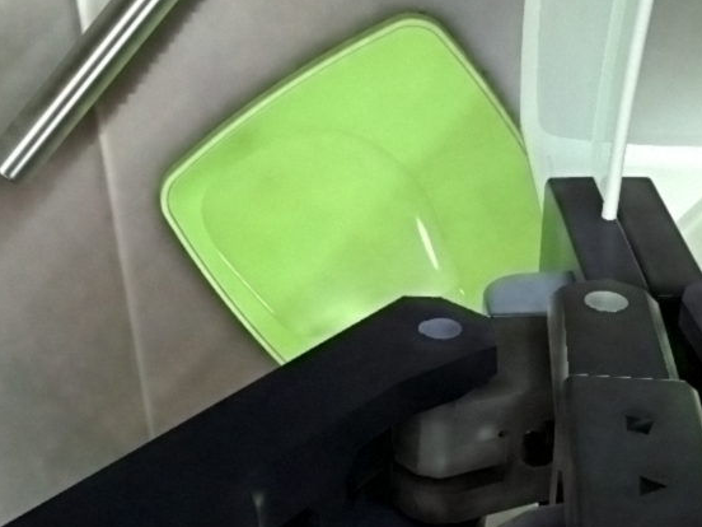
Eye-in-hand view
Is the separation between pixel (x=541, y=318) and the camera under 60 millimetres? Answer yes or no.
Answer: no
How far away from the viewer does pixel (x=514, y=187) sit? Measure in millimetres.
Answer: 375 millimetres
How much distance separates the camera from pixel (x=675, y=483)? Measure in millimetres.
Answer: 91 millimetres
